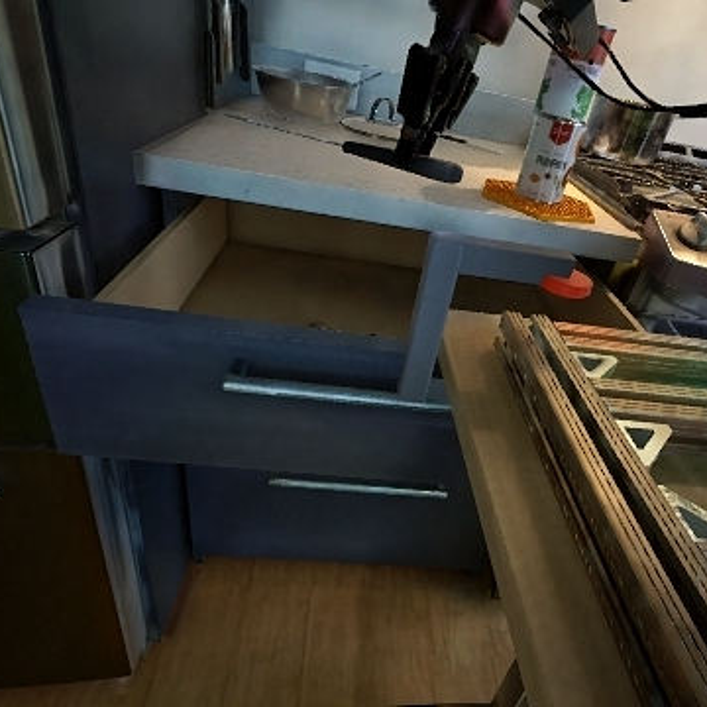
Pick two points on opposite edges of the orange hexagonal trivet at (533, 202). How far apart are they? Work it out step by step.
True size ≈ 16.8 cm
Edge pixels: (483, 189), (594, 218)
Apparent size = √((594 − 483)² + (218 − 189)²) = 115 px
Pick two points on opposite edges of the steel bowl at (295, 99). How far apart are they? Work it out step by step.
True size ≈ 16.2 cm
Edge pixels: (259, 87), (347, 105)
Apparent size = √((347 − 259)² + (105 − 87)²) = 90 px
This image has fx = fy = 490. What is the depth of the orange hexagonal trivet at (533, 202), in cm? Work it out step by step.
Depth = focal length × true size / apparent size = 490 × 16.8 / 115 = 71.6 cm
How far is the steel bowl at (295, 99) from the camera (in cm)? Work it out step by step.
Depth = focal length × true size / apparent size = 490 × 16.2 / 90 = 88.2 cm
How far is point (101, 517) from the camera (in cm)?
65.4
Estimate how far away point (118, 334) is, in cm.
39.9
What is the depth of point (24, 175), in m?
0.417
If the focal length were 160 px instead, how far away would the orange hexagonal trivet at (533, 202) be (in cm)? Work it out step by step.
Depth = focal length × true size / apparent size = 160 × 16.8 / 115 = 23.4 cm
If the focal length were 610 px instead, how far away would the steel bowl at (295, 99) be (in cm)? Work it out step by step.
Depth = focal length × true size / apparent size = 610 × 16.2 / 90 = 109.8 cm
